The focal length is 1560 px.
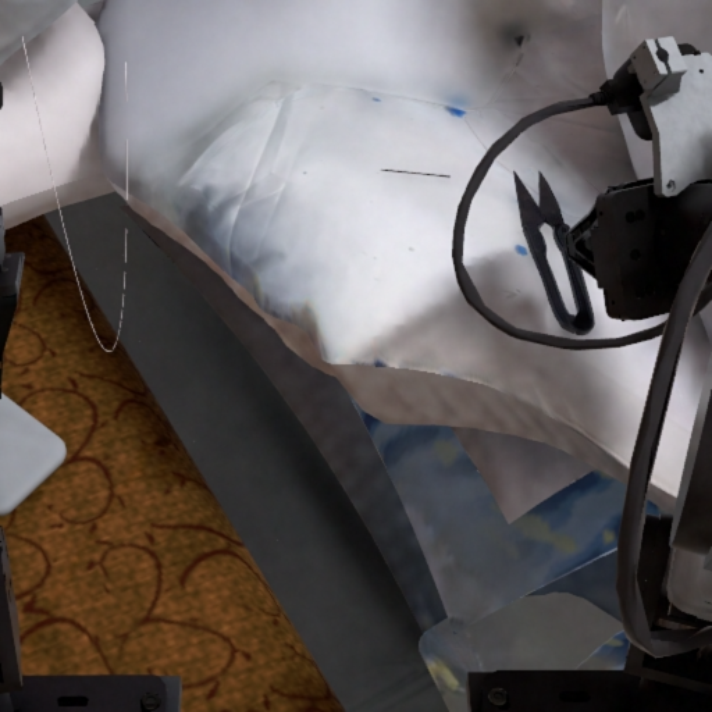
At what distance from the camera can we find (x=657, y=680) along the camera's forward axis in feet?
2.262

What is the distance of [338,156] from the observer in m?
0.980

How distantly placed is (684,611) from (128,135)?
581mm

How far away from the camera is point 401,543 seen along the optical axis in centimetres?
128.8

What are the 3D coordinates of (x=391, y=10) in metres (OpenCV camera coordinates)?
(0.024, -0.238, 1.075)

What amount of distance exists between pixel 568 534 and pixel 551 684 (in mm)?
388

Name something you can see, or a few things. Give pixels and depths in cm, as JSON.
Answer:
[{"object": "dark thread snips", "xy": [552, 213], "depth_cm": 94.8}]

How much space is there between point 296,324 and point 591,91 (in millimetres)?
276

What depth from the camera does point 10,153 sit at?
3.636 ft

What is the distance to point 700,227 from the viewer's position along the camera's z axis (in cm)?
75.2

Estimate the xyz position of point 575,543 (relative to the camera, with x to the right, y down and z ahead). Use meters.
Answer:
(0.160, 0.137, 1.143)

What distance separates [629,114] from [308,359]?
0.272m

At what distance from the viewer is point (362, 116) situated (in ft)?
3.333

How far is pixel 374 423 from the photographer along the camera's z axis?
1.224 meters

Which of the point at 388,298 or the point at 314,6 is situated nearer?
the point at 388,298

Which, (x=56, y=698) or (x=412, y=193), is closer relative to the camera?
(x=56, y=698)

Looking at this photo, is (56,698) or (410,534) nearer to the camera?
(56,698)

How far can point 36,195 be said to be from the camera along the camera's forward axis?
44.50 inches
